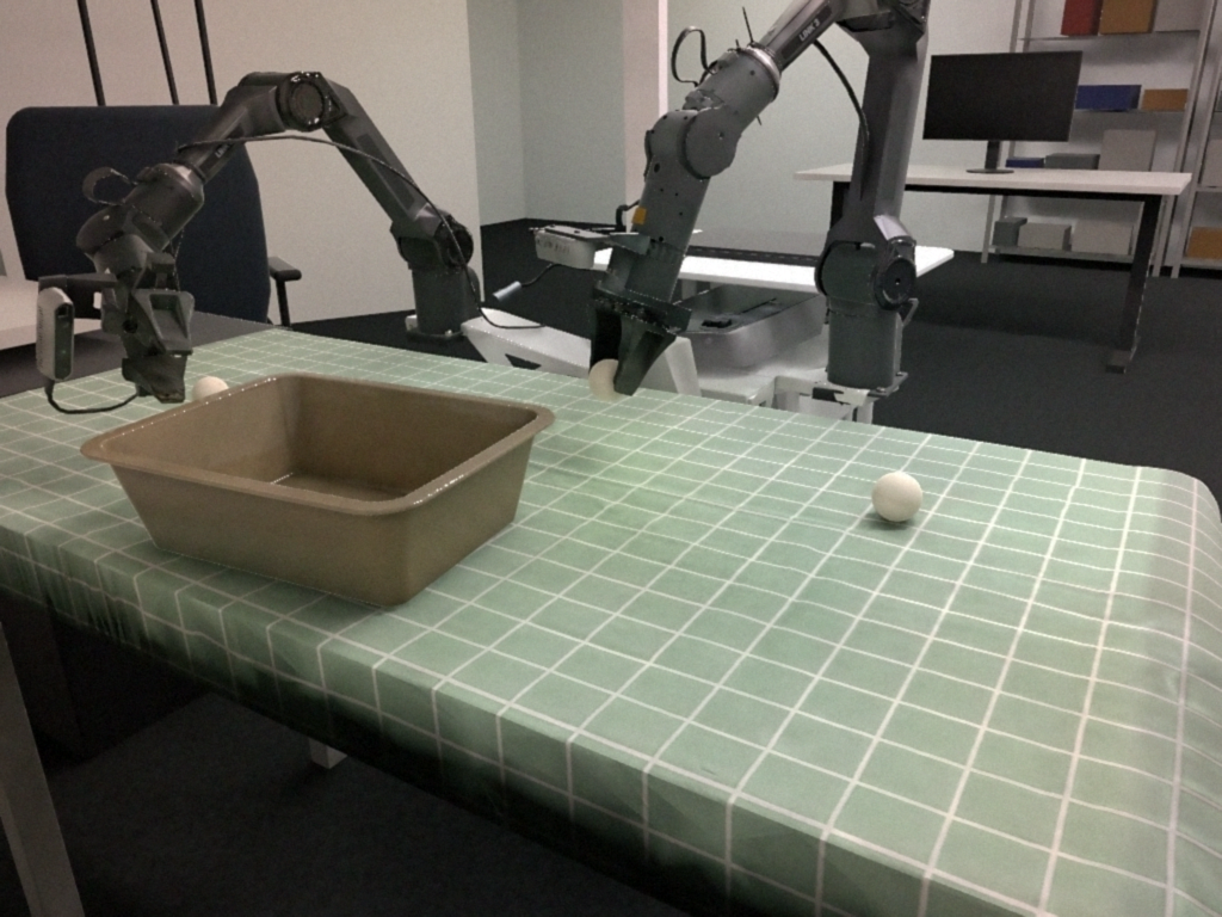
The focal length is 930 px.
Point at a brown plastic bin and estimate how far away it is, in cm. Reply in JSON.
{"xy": [334, 503], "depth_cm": 59.1}
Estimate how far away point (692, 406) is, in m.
1.06
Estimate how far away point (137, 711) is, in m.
1.66
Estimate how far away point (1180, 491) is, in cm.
81.8
